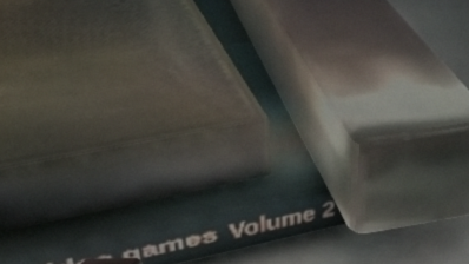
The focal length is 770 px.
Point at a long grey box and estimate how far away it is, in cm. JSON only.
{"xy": [374, 165], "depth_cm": 16.5}
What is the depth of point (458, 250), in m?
0.197
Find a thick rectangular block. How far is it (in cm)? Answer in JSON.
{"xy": [112, 130], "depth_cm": 18.0}
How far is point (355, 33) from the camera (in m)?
0.202
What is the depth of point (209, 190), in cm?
19.1
